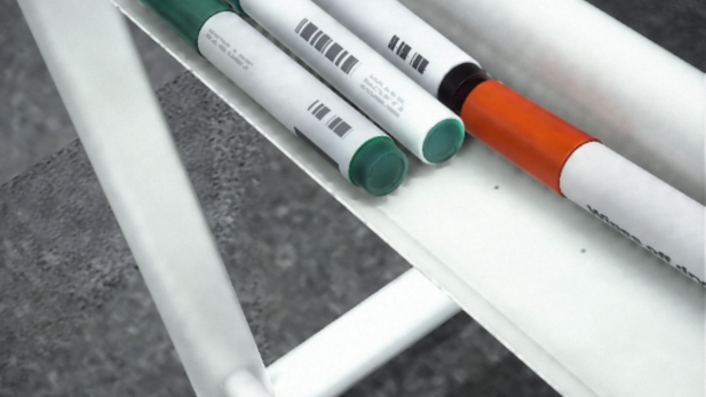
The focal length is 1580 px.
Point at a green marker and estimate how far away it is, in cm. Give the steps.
Location: (283, 7)
Endpoints: (334, 88), (367, 45)
Size in the image = √((367 - 334)² + (88 - 45)²) = 54 px
True size ≈ 1.7 cm
Depth = focal length × true size / size in the image = 1580 × 1.7 / 54 = 49.7 cm
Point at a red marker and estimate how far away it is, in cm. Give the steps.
Location: (621, 187)
Endpoints: (627, 236), (663, 181)
Size in the image = √((663 - 627)² + (236 - 181)²) = 66 px
True size ≈ 1.7 cm
Depth = focal length × true size / size in the image = 1580 × 1.7 / 66 = 40.7 cm
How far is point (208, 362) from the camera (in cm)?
121.8
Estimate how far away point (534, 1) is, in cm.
46.7
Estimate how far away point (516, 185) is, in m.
0.454
